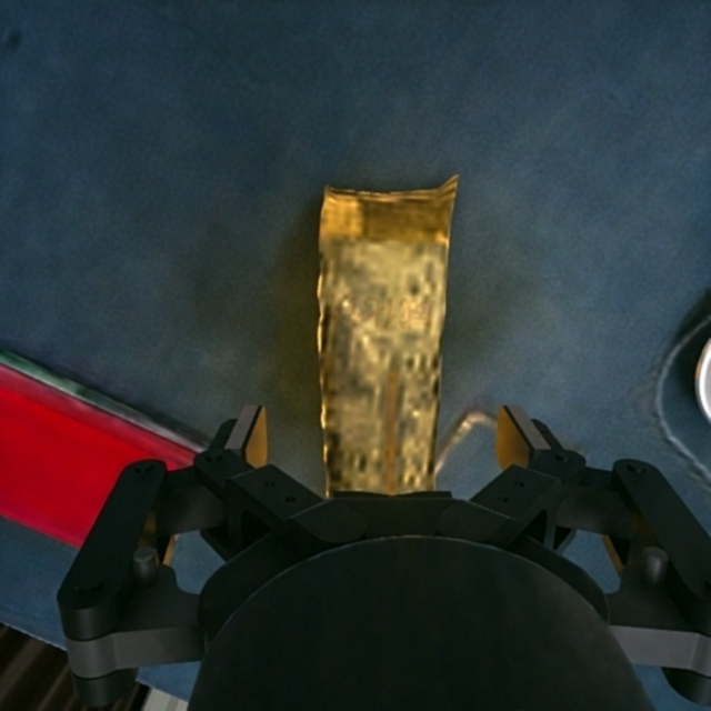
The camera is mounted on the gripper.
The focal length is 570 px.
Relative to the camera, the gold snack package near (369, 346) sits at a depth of 22 cm.
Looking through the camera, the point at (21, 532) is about 29 cm away.
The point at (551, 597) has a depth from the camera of 8 cm.
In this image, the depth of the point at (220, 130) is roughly 23 cm.
